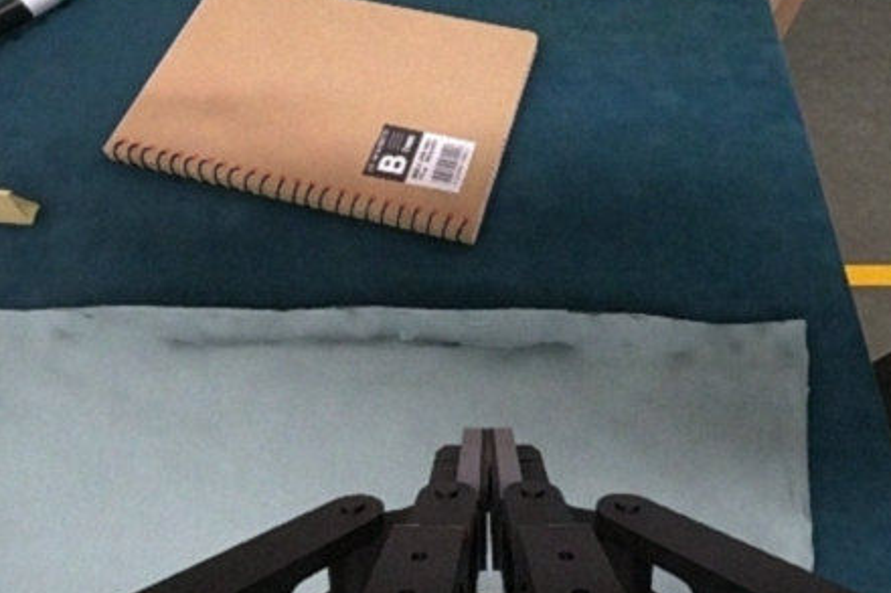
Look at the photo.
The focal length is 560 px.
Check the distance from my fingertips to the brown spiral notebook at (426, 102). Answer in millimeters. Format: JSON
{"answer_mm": 249}

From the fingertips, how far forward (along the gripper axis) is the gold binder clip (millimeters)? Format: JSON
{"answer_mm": 164}

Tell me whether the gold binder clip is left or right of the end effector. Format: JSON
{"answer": "left"}

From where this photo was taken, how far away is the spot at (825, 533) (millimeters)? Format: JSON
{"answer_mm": 247}

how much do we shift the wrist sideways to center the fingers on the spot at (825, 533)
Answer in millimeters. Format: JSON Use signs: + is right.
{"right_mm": 149}

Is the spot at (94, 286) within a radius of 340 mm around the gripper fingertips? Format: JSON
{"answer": true}

